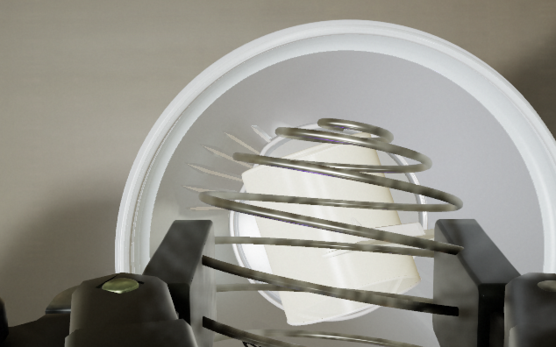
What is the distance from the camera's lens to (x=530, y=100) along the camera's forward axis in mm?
279

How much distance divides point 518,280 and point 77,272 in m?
0.213

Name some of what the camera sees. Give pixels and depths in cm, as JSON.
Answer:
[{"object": "silver spring", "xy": [217, 199], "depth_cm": 12.4}]

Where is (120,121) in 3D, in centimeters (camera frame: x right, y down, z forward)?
(-5.7, -1.9, 28.4)

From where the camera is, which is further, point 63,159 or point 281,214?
point 63,159

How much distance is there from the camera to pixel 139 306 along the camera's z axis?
9.1cm

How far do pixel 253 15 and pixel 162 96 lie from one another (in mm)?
44

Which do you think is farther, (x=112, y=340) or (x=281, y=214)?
(x=281, y=214)

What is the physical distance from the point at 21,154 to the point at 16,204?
0.059 ft

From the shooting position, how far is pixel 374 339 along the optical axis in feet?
0.508

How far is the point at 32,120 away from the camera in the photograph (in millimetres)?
285

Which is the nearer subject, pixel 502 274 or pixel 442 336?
pixel 502 274

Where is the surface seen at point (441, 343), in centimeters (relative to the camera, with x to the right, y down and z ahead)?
(2.8, 2.9, 13.5)

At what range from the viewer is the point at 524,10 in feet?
0.917

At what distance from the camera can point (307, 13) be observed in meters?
0.282

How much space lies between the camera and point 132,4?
0.932 feet

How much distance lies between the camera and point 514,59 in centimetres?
27.9

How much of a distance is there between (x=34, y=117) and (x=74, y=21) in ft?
0.123
